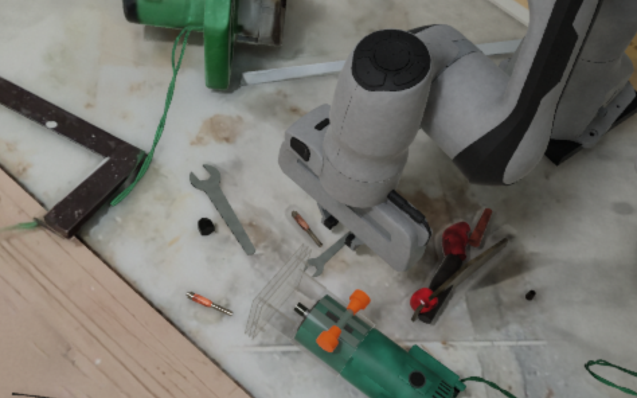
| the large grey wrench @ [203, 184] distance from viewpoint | 0.934 m |
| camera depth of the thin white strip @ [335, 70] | 1.078 m |
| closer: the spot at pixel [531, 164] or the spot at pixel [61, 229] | The spot at pixel [531, 164] |
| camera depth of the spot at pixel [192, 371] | 0.778 m |
